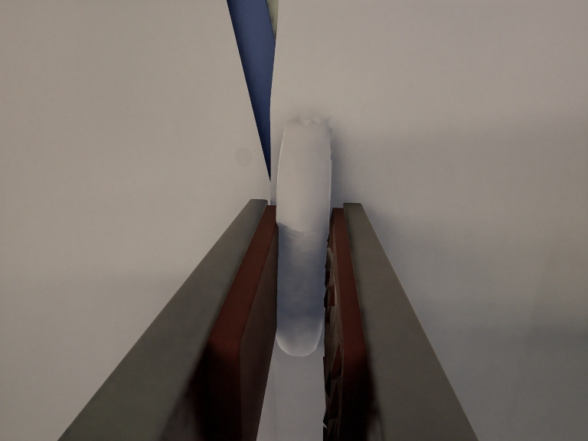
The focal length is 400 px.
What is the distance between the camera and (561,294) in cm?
7.9

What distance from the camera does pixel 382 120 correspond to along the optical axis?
0.235 ft

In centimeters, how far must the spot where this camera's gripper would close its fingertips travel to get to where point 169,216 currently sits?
5.7

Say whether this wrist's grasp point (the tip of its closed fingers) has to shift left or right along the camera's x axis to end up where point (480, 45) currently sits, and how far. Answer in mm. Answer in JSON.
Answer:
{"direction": "right", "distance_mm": 30}

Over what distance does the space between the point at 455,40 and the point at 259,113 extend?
0.050 m

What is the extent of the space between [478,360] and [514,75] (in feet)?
0.192

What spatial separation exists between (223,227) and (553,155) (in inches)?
3.13

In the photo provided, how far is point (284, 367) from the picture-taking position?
0.301 feet

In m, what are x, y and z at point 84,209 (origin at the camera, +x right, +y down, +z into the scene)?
(-0.070, -0.004, 0.133)

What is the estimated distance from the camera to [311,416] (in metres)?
0.098

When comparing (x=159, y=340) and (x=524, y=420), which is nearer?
(x=159, y=340)

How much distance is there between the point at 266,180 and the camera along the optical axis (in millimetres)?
103

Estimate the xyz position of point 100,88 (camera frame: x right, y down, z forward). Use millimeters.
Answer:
(-56, -38, 116)

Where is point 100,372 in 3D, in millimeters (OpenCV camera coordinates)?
(-76, 59, 156)

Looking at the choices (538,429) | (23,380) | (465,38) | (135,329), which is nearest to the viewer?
(465,38)

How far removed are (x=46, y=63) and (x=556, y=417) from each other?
16.5 centimetres

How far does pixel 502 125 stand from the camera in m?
0.071

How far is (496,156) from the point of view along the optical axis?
0.073 metres

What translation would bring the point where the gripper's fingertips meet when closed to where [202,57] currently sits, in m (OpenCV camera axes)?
(-0.025, -0.048, 0.022)

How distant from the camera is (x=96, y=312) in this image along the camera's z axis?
146mm

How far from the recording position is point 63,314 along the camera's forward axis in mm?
154

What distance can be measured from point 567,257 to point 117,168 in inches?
4.66

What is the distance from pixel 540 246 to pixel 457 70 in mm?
37

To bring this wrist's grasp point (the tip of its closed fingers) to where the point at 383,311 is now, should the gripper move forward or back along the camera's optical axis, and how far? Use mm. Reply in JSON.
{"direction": "back", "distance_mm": 39}

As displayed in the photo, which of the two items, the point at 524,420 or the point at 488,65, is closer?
the point at 488,65

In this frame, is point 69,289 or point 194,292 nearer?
point 194,292

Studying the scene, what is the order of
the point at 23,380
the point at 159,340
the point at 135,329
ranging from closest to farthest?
1. the point at 159,340
2. the point at 135,329
3. the point at 23,380
